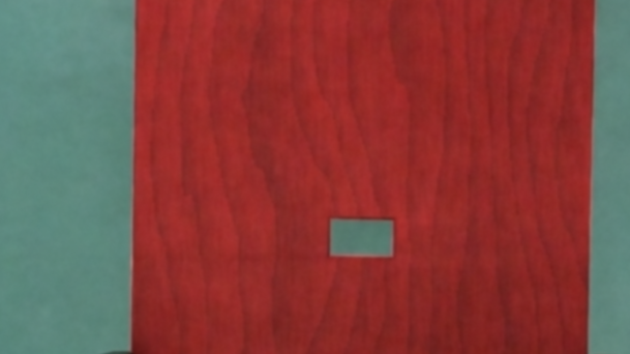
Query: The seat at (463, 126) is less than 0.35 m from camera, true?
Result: Yes.
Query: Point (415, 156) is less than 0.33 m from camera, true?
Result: Yes.
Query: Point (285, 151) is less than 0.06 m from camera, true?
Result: No.
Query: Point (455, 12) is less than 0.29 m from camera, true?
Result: Yes.
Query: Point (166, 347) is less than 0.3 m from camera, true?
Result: Yes.
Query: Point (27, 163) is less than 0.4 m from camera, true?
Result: Yes.
